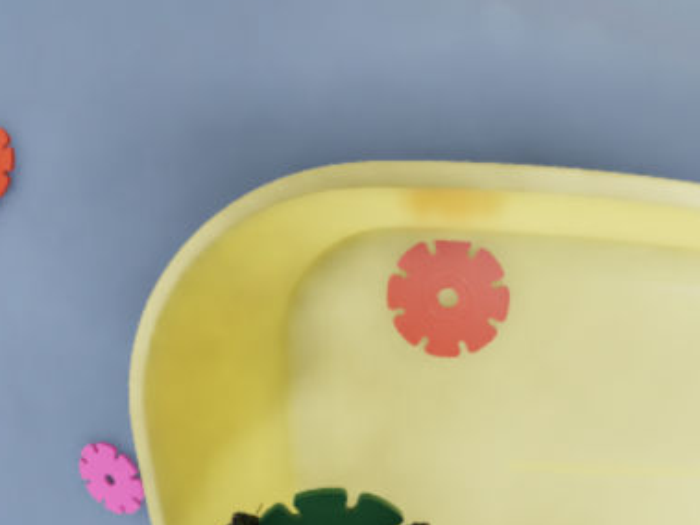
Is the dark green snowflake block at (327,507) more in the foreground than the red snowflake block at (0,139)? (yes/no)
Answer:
Yes
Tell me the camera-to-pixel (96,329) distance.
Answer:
Around 17.2 centimeters
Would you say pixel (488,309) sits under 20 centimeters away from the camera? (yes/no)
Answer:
Yes
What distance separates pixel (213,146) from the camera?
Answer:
Around 15.1 centimeters
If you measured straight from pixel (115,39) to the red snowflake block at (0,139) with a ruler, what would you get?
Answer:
Around 6.4 centimeters
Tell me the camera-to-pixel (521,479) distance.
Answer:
Around 13.9 centimeters
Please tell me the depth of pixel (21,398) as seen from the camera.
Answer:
Around 18.9 centimeters
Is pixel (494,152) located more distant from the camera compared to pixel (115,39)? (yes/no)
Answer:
No
